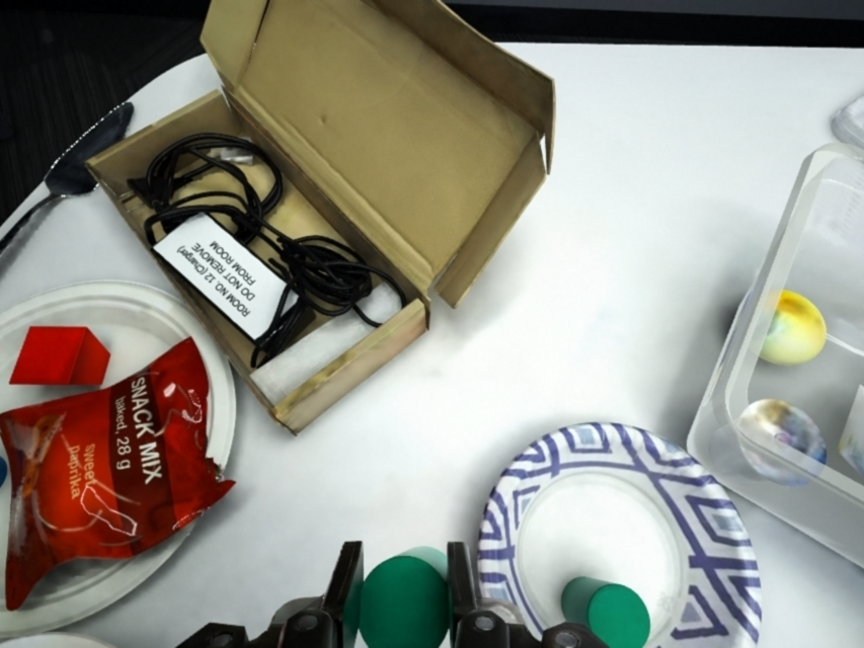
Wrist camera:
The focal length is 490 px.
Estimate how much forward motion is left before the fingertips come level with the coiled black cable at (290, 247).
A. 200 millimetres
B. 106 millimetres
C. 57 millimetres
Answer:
A.
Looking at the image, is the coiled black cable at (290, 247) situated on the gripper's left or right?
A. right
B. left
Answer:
B.
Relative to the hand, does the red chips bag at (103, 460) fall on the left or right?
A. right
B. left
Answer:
B.
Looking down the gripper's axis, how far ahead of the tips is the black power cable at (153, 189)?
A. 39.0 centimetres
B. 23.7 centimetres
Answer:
B.
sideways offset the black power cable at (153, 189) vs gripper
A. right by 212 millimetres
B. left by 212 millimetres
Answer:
B.
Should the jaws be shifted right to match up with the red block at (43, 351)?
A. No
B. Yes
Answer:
A.
